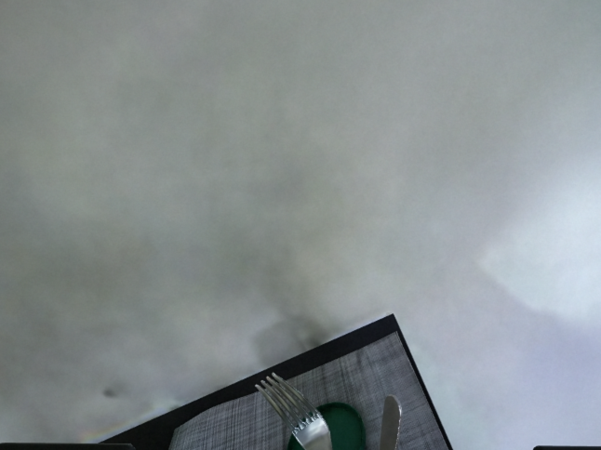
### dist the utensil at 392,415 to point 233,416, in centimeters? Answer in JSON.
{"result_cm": 33.2}

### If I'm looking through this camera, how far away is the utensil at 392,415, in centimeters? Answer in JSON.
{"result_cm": 19.8}

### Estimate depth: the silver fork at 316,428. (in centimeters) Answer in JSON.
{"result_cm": 24.0}

